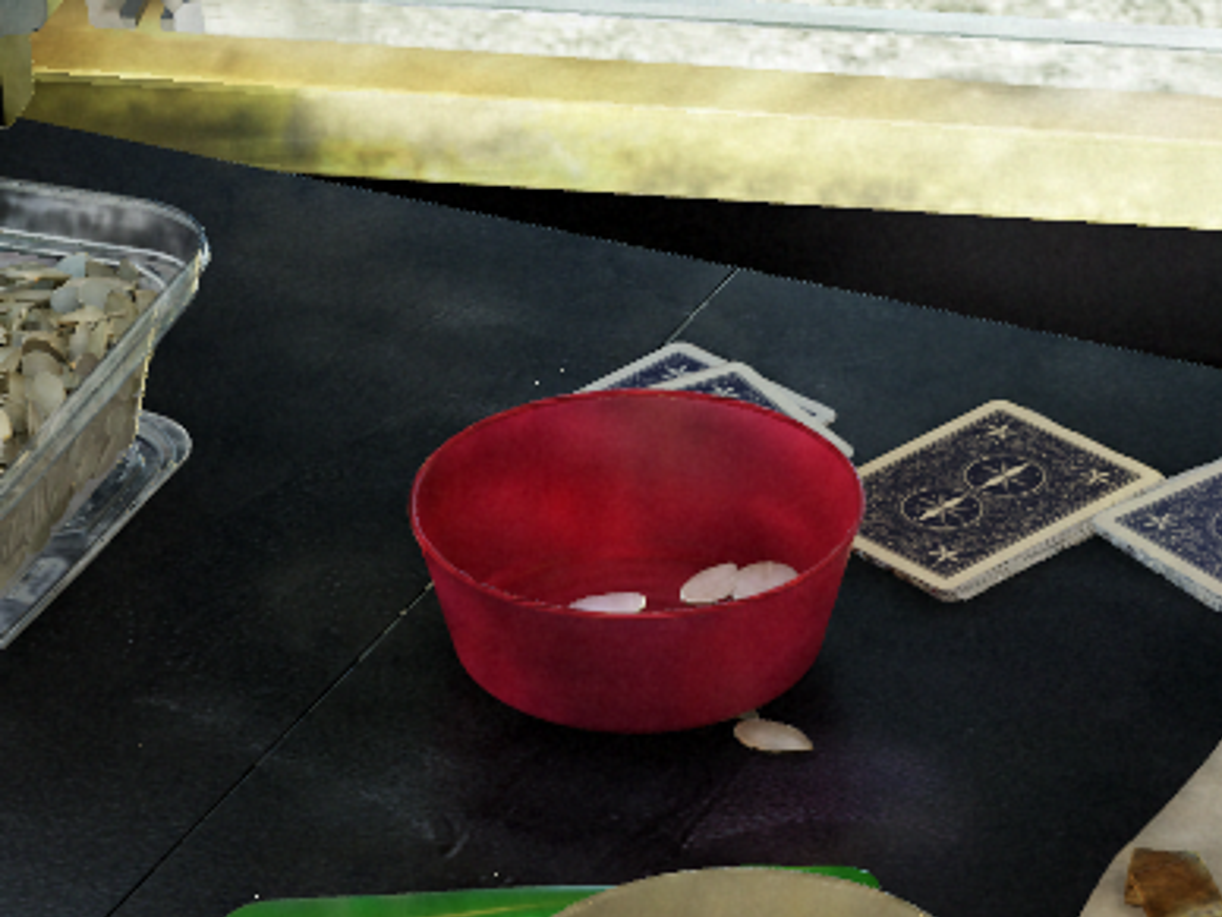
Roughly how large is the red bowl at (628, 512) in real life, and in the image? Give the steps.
Actual span: about 10.8 cm
Opposite edges: (425, 560), (847, 560)
Apparent span = 847 - 425 = 422 px
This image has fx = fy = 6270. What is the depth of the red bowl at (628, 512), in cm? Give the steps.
Distance = focal length * actual span / apparent span = 6270 * 10.8 / 422 = 160.5 cm
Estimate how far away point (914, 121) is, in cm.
195.0
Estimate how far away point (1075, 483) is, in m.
1.72
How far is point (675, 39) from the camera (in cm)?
197.9
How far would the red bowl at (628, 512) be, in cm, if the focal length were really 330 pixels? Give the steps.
Distance = focal length * actual span / apparent span = 330 * 10.8 / 422 = 8.4 cm
